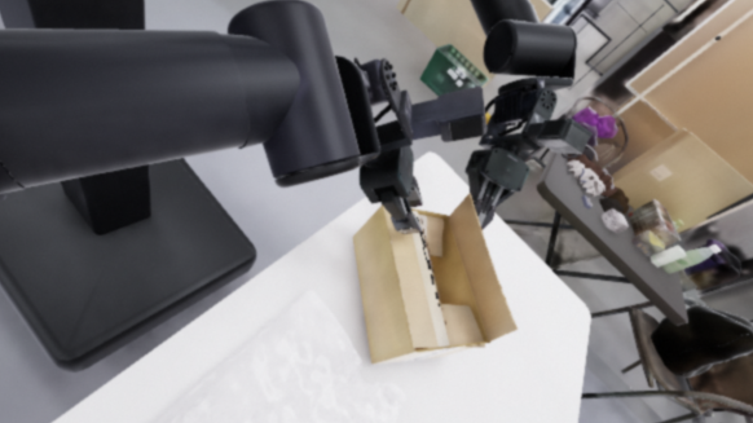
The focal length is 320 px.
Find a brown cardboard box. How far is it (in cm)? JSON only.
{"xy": [430, 286], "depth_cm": 46.4}
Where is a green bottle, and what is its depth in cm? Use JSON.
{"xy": [704, 255], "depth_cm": 127.9}
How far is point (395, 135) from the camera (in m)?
0.358
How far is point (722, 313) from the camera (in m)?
1.553
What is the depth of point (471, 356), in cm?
57.2
